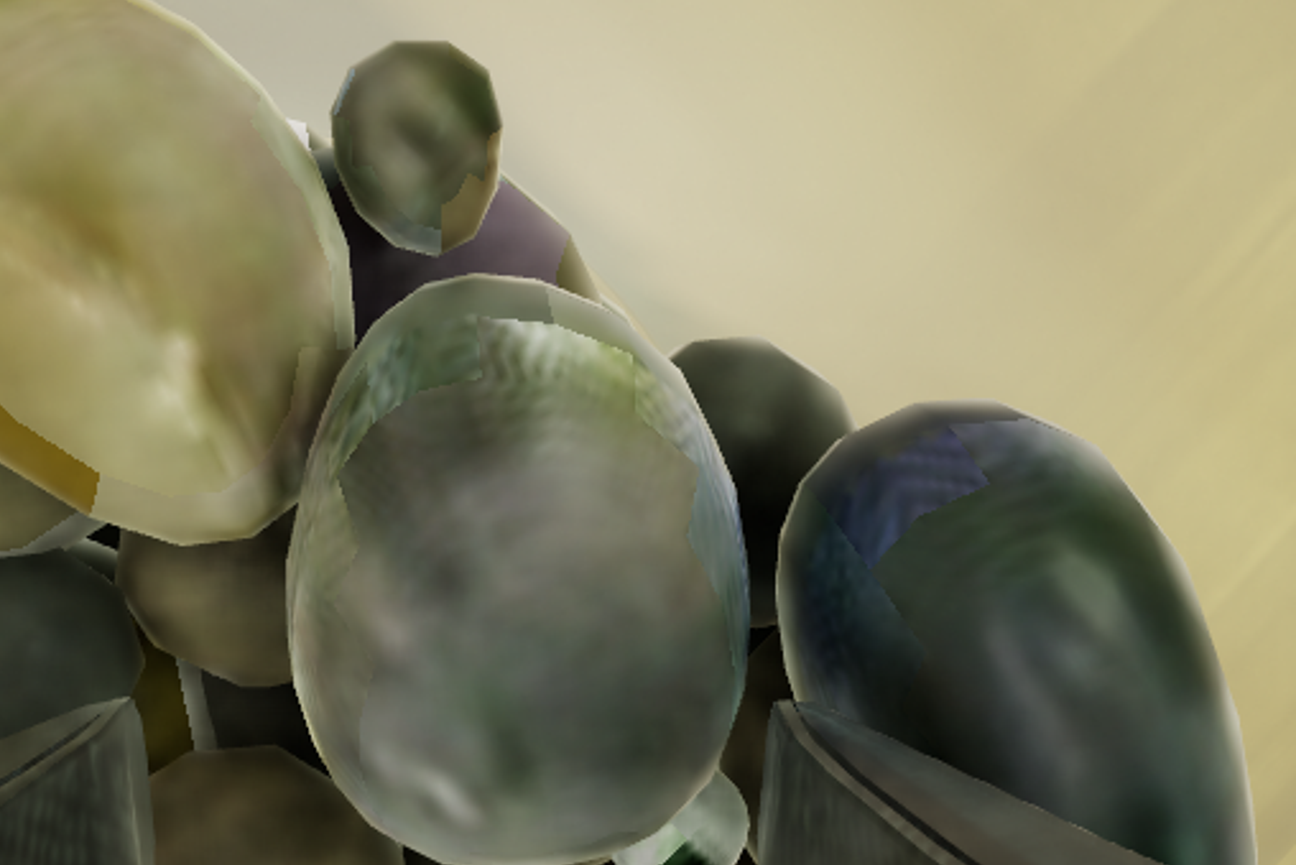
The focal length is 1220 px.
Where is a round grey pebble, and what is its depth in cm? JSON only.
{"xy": [483, 491], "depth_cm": 7.5}
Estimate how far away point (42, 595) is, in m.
0.103
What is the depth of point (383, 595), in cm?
7.7
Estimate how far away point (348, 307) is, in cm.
8.9
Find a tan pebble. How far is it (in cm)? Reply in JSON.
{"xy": [133, 378], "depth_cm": 7.9}
